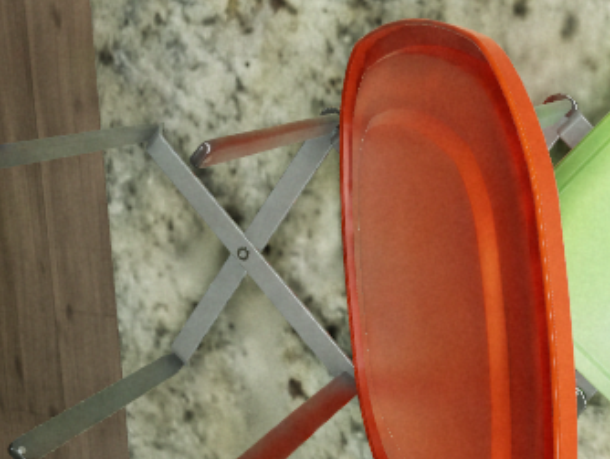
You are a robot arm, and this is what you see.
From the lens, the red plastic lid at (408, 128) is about 21.6 cm away.
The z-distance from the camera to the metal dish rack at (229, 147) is 23.1 cm.
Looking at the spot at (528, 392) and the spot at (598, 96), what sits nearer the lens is the spot at (528, 392).
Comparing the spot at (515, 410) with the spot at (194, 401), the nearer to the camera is the spot at (515, 410).
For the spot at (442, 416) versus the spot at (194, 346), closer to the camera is the spot at (442, 416).
